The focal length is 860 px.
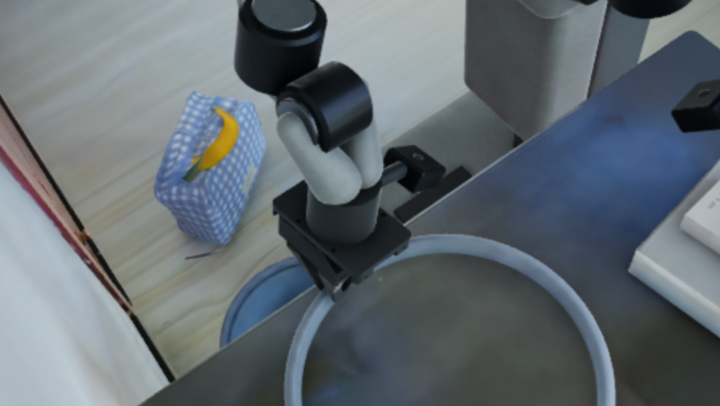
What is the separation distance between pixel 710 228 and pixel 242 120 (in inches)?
41.02

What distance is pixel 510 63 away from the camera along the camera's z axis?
3.550 ft

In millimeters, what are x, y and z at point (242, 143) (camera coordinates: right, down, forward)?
(-222, -114, 1619)

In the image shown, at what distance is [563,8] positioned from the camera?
0.900 meters

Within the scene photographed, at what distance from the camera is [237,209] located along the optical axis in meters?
1.646

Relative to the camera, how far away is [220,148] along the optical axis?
60.49 inches

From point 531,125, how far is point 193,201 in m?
0.675

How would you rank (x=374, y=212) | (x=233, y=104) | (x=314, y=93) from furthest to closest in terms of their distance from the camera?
(x=233, y=104) > (x=374, y=212) > (x=314, y=93)

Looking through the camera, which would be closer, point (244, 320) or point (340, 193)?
point (340, 193)

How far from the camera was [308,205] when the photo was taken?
0.672 meters

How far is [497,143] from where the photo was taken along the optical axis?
1501 mm

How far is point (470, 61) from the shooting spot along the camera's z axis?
1175mm

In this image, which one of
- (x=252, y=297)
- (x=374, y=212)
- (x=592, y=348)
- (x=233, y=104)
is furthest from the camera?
(x=233, y=104)

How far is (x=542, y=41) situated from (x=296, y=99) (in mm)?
475

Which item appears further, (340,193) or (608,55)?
(608,55)

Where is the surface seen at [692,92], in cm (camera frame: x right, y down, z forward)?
(26.3, -8.7, 67.7)

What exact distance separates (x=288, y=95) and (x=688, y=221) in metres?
0.373

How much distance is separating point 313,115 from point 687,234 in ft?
1.207

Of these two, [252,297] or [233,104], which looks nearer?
[252,297]

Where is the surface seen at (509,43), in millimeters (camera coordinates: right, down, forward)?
(184, -197, 1057)

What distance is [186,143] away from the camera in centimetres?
157.5

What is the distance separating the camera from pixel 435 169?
728mm

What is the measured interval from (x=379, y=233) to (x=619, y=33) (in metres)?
0.611
